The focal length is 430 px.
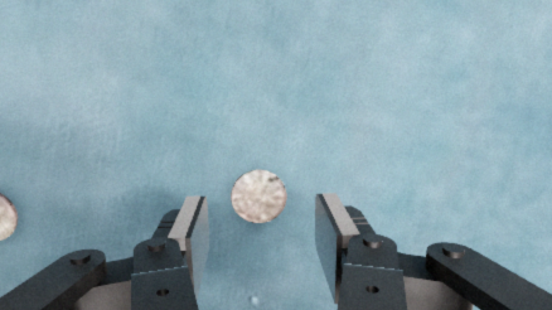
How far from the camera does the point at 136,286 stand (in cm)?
8.4

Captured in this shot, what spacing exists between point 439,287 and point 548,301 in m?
0.02

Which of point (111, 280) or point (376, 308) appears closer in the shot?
point (376, 308)

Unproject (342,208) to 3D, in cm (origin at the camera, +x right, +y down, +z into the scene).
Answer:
(2.1, 1.7, 14.0)

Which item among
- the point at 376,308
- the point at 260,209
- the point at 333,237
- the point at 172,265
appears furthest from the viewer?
the point at 260,209

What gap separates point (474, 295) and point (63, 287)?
0.09 m

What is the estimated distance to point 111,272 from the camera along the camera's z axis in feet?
0.35

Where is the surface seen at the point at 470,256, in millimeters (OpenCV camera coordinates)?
(47, 25, 108)

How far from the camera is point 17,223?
190 mm

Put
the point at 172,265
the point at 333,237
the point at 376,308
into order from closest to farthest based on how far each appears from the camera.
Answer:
1. the point at 376,308
2. the point at 172,265
3. the point at 333,237

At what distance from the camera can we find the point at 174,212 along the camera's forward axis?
147 millimetres

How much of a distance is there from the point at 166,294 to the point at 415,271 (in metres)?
0.06

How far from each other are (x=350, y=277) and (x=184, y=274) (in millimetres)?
34

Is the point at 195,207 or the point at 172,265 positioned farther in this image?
the point at 195,207

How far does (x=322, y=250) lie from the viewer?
14.6 cm

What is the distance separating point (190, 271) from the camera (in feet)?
0.40

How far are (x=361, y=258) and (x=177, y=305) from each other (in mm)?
48

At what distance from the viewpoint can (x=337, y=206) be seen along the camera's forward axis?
0.14 metres

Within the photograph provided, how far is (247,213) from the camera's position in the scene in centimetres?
19.4

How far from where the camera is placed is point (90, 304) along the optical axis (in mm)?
102

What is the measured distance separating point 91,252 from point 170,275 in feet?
0.11

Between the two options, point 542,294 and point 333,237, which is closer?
point 542,294

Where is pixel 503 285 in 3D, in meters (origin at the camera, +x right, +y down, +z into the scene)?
(0.048, 0.028, 0.095)
